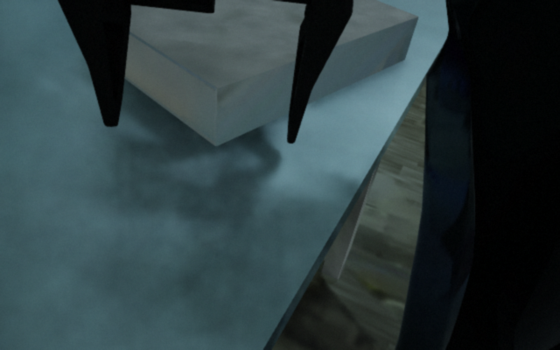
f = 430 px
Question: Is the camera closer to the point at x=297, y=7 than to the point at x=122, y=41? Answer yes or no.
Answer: no

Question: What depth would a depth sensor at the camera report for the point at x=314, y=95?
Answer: 31cm

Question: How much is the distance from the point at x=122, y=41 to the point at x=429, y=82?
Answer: 18cm

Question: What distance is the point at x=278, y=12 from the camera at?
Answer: 33cm

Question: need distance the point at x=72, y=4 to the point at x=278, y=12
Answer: 16cm

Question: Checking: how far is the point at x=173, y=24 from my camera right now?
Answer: 29cm

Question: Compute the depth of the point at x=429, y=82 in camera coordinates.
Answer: 25cm

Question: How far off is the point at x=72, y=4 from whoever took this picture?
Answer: 21cm

